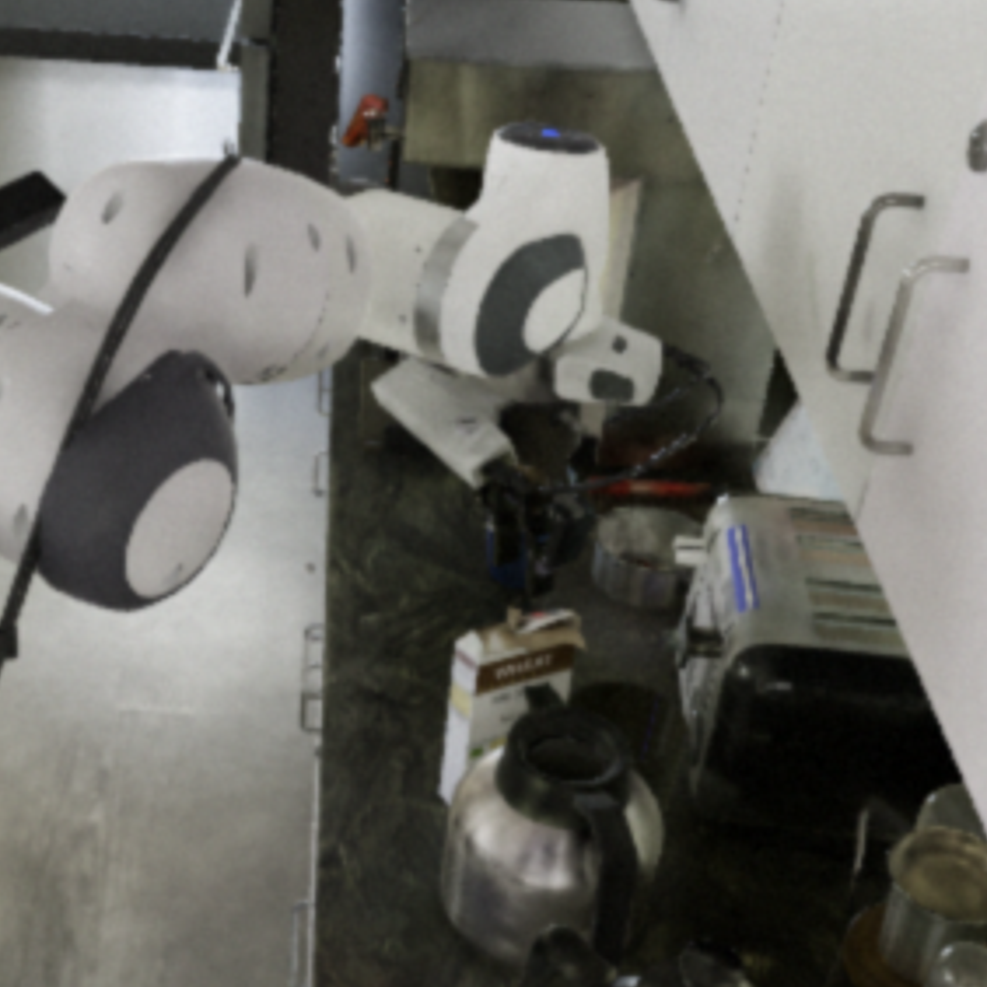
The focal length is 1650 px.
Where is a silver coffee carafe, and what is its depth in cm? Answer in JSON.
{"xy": [547, 803], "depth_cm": 119.4}
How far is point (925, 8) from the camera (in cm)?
86.5
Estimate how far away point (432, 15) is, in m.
1.680
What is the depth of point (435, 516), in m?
1.765
